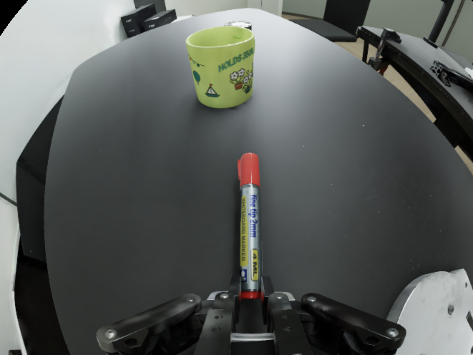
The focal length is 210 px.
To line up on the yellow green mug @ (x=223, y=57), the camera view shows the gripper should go up.
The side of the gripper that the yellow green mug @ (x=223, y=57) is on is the left.
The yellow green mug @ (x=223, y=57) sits 7.5 inches from the camera.
